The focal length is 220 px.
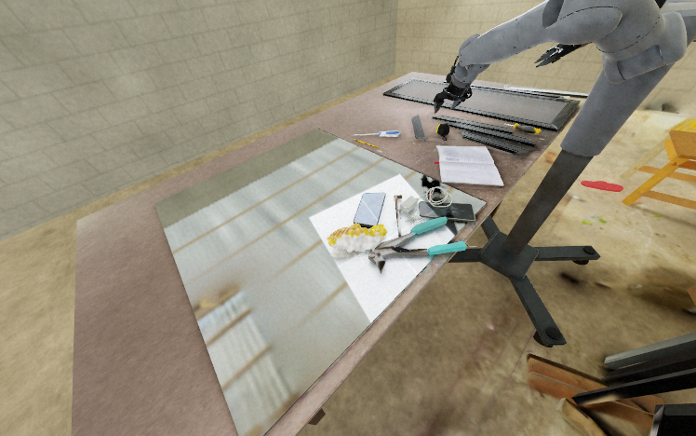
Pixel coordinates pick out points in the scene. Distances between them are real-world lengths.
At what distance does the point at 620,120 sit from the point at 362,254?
38.49 inches

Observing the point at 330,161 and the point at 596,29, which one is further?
the point at 330,161

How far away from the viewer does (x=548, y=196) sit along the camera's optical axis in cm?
104.6

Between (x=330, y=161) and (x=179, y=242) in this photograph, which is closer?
(x=179, y=242)

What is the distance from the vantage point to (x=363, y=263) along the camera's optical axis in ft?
2.159

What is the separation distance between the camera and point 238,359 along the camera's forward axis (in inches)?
20.28

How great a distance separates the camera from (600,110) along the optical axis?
765mm

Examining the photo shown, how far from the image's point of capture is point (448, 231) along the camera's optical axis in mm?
706

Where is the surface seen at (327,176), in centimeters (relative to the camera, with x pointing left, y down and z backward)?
(9.3, -18.3, -98.1)

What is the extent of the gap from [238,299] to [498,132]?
128.6 cm

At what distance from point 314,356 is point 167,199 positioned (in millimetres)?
956

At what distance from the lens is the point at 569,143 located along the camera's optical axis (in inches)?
34.60

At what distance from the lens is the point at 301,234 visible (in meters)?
0.762

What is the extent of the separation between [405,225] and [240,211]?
632 mm

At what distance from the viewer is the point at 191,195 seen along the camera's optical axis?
3.248 feet

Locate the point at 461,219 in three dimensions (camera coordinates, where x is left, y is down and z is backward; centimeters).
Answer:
(-36.3, 0.4, -72.3)

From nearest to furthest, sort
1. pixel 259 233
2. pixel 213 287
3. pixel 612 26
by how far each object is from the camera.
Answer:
pixel 612 26 < pixel 213 287 < pixel 259 233
